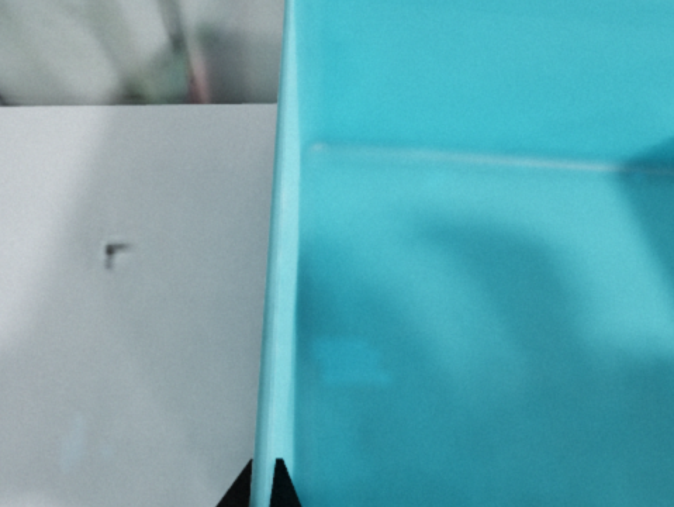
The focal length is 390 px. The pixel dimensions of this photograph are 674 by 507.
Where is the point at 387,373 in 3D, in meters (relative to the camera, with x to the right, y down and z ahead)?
(0.023, 0.056, 0.188)

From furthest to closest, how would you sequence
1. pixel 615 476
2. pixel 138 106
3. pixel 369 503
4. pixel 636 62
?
pixel 138 106, pixel 636 62, pixel 615 476, pixel 369 503

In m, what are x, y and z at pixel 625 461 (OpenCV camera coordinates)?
(0.127, 0.092, 0.185)

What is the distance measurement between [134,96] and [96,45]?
3.8cm

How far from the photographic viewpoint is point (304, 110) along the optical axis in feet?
0.723

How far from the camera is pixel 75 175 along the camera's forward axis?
0.219 m

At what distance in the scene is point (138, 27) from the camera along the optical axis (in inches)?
8.57

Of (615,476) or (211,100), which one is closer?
(615,476)

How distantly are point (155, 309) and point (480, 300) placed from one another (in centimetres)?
16.8

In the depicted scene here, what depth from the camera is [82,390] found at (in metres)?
0.166

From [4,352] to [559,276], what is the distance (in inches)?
11.17

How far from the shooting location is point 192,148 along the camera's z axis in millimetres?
241

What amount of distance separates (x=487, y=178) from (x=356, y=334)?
14.1 cm

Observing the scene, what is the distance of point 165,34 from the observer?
0.737 ft

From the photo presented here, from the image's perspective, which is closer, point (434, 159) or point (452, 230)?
point (452, 230)

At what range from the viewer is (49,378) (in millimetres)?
166

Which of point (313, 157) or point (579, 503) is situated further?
point (313, 157)

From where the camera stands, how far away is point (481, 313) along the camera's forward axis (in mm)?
211

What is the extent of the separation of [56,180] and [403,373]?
220 mm

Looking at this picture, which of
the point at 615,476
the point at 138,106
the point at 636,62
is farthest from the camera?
the point at 138,106

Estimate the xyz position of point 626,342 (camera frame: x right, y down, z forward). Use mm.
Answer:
(149, 46, 215)

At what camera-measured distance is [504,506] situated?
169 mm

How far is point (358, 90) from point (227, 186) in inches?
3.72
